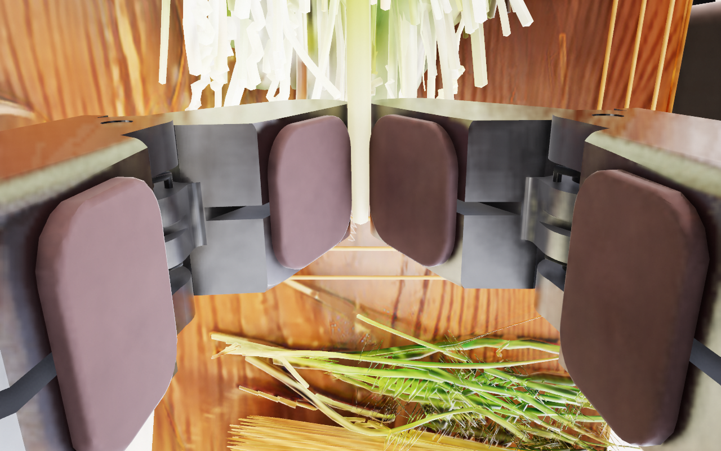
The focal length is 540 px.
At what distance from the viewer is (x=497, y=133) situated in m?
0.097

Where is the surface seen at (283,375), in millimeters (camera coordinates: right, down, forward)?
(-42, 81, 290)

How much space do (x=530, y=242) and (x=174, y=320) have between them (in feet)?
0.215

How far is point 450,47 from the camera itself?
21.2cm

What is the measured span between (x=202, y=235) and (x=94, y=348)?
0.155 ft

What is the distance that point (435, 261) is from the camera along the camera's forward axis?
0.109m

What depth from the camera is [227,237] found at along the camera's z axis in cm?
10.2

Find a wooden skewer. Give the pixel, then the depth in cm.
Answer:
[322, 277], 28.0 cm

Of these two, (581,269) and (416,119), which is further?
(416,119)

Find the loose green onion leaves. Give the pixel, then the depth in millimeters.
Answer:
(510, 429), 306 millimeters

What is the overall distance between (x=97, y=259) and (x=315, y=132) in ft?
0.203

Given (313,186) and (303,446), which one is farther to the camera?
(303,446)

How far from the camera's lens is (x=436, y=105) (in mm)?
121

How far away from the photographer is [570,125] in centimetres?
8.5

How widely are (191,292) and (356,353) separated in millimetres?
203

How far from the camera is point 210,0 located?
199mm

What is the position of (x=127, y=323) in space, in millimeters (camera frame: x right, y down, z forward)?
(-27, 11, 61)

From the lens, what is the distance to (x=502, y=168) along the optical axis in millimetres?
99

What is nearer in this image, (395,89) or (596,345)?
(596,345)
